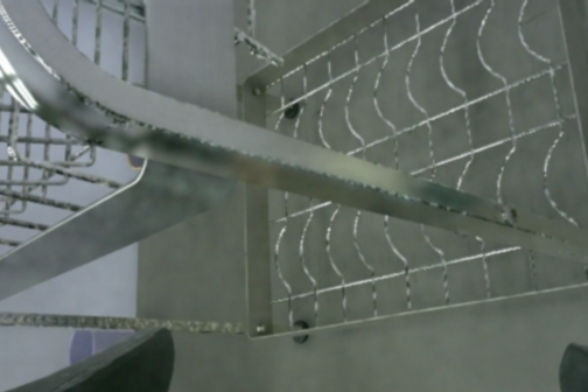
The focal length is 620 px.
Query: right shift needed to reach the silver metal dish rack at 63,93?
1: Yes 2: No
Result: 2
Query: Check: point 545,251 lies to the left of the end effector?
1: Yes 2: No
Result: 2
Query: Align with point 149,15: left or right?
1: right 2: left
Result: 2
